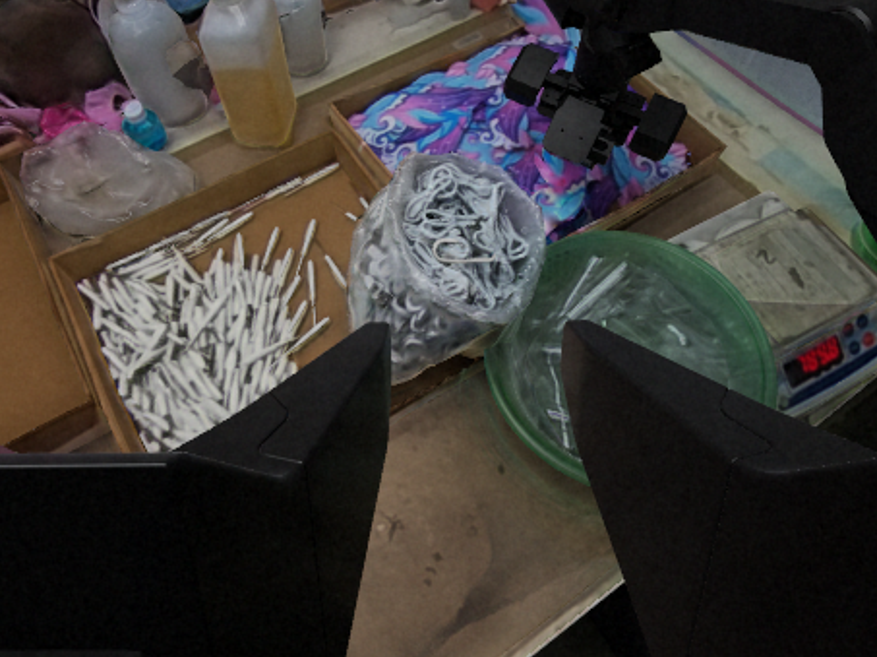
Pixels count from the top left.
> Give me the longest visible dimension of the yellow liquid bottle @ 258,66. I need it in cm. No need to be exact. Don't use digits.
Nineteen centimetres.
